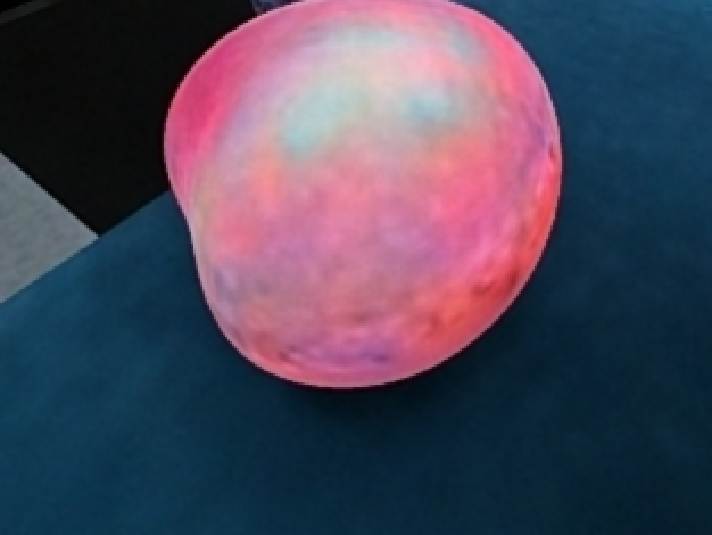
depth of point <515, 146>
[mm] It's 67 mm away.
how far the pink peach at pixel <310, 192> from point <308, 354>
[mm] I'd say 24 mm.
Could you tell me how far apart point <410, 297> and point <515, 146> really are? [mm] About 27 mm apart.
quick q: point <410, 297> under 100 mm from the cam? Yep
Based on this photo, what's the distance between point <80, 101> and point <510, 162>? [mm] roughly 259 mm
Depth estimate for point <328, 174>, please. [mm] Point <328, 174> sits about 63 mm away.
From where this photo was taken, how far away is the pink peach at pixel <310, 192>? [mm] That's 63 mm.
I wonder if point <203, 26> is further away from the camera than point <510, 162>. Yep
